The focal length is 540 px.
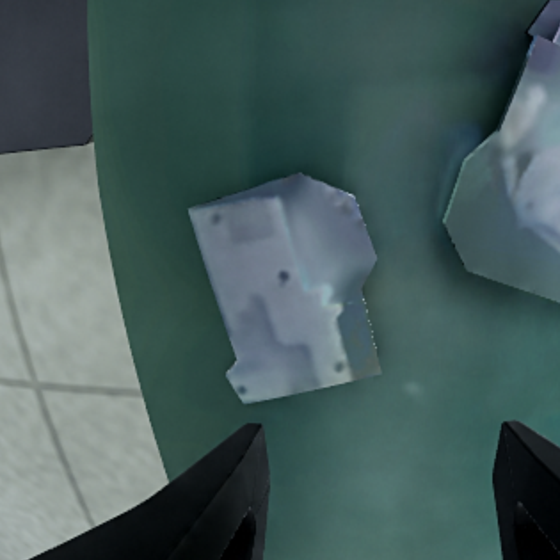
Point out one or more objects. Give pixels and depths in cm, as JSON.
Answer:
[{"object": "grey plate", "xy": [271, 285], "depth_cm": 11.5}]

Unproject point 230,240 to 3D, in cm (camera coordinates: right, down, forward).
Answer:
(-1.0, -0.8, 11.2)

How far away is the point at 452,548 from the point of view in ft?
0.491

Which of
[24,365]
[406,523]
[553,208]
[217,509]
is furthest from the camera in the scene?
[24,365]

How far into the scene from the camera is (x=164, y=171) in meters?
0.109

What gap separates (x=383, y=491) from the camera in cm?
14.0

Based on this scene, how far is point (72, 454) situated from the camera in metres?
1.165

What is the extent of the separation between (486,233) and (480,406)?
5.1 centimetres

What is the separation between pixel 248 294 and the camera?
4.58 inches

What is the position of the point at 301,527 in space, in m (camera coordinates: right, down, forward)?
(0.004, 0.073, 0.149)

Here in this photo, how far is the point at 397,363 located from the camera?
0.122 meters

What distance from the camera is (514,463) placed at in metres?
0.074

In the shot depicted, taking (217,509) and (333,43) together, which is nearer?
(217,509)

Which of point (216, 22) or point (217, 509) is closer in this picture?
point (217, 509)

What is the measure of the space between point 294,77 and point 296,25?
0.40 inches

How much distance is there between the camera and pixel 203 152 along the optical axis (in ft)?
0.348

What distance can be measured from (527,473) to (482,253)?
47mm

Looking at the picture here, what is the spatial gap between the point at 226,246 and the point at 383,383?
0.161ft
